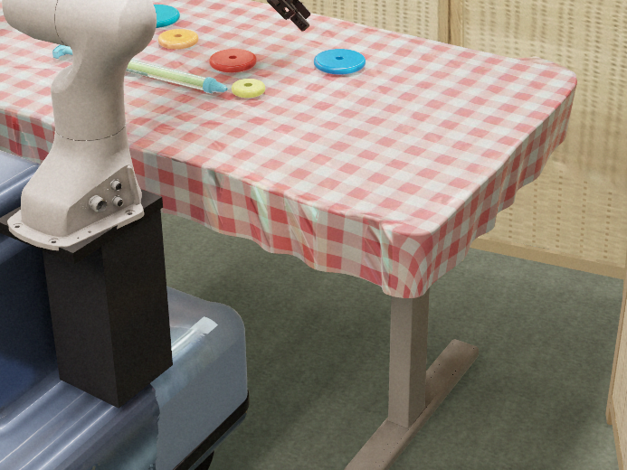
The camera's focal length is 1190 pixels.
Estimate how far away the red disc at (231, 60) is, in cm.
248.1
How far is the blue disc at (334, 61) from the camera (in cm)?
247.3
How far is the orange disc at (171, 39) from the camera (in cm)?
255.4
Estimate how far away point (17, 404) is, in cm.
204.2
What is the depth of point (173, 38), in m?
2.565
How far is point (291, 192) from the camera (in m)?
2.020
